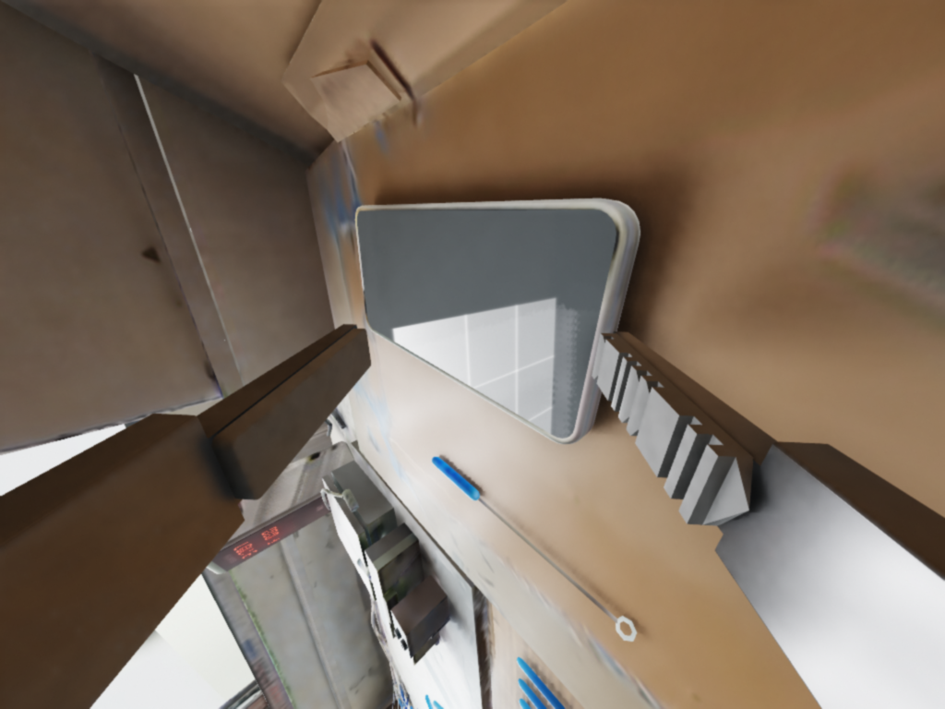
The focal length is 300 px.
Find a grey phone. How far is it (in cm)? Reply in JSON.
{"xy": [484, 301], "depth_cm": 11.6}
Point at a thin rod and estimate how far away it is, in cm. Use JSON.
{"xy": [469, 487], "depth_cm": 17.4}
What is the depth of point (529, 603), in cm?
16.4
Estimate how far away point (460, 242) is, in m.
0.118
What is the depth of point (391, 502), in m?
0.309
